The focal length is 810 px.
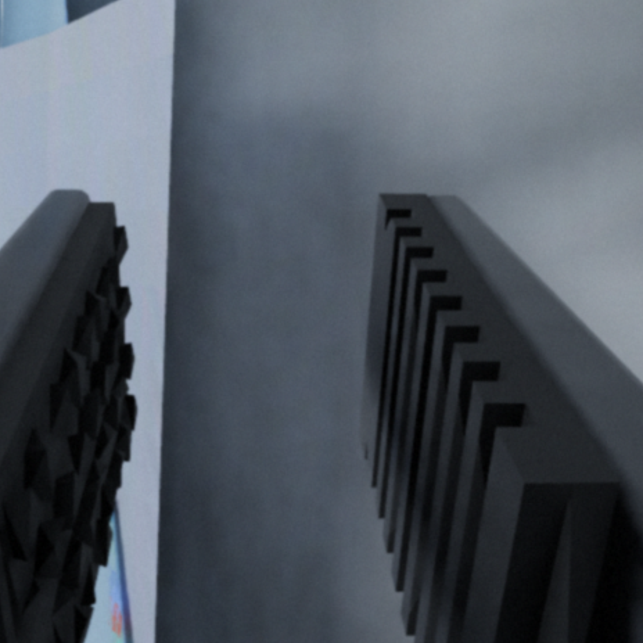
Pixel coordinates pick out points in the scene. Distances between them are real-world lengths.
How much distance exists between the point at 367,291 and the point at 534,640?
0.277ft

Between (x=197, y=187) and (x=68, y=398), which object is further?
(x=197, y=187)

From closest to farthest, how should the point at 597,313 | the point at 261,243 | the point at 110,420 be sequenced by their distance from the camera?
the point at 110,420, the point at 597,313, the point at 261,243

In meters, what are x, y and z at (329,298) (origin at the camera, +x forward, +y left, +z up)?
(0.124, -0.001, 0.003)

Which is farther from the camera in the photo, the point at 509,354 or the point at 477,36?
the point at 477,36

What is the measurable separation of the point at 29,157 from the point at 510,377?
0.356ft

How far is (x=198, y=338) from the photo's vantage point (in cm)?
13.6

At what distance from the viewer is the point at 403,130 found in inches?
4.55

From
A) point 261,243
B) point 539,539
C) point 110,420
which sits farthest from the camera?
point 261,243

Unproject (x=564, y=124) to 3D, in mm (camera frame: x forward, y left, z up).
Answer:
(105, -31, 25)

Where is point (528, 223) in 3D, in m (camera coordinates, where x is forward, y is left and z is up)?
(0.108, -0.027, 0.013)

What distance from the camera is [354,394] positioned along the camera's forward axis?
0.403ft

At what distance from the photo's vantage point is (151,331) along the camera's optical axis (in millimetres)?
97

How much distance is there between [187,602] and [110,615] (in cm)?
3.6

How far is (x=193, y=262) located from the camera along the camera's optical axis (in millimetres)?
136

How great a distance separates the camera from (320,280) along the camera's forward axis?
0.407 feet

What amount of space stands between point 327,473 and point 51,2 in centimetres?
8.5

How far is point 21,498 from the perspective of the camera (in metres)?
0.035

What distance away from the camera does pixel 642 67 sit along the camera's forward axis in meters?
0.100

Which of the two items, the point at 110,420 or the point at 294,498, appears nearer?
the point at 110,420

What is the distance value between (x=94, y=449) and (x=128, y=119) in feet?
0.184

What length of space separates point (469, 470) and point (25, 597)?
22 millimetres

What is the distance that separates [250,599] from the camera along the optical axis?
13.5cm
